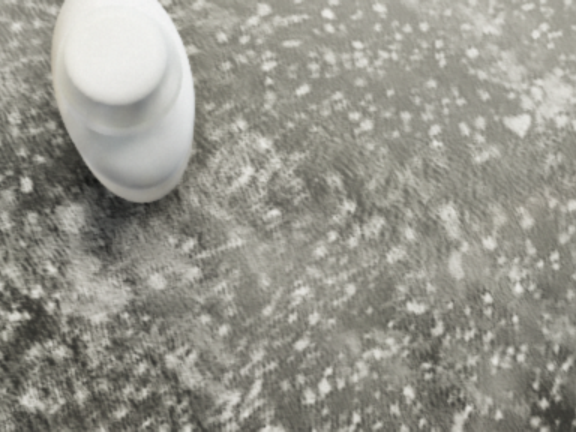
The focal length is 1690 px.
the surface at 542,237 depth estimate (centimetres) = 35.8
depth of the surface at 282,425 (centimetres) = 35.2
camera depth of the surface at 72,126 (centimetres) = 31.3
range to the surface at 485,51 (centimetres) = 36.0
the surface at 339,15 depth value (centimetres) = 35.9
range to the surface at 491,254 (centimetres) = 35.7
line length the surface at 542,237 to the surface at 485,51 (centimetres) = 4.1
